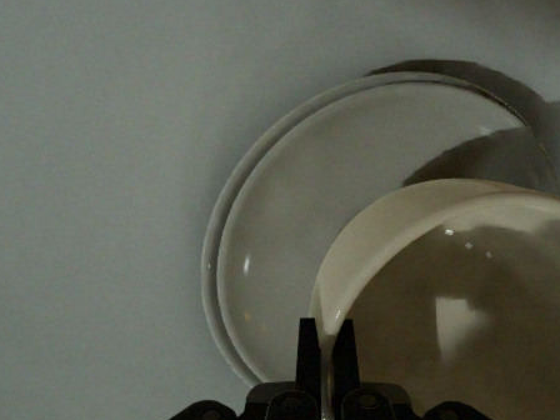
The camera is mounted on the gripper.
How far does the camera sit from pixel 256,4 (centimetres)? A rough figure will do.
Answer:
23 centimetres.
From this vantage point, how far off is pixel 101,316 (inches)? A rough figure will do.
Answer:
10 inches.
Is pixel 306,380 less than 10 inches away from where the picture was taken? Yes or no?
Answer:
Yes.
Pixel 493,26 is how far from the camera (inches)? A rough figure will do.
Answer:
10 inches.
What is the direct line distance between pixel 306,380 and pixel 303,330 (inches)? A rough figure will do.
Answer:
1 inch.
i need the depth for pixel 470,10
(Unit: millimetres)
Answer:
246 millimetres.
